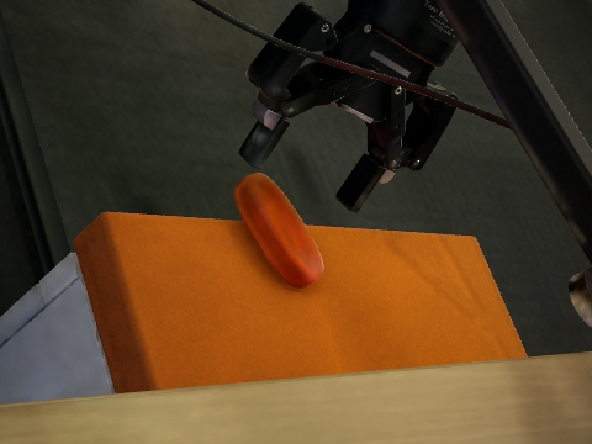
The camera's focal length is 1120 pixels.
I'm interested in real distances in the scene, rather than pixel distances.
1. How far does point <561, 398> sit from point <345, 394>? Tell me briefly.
Approximately 6.7 in.
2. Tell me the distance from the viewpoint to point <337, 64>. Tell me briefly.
About 24.5 in from the camera.
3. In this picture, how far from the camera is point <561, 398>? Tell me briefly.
I'd estimate 24.4 in.
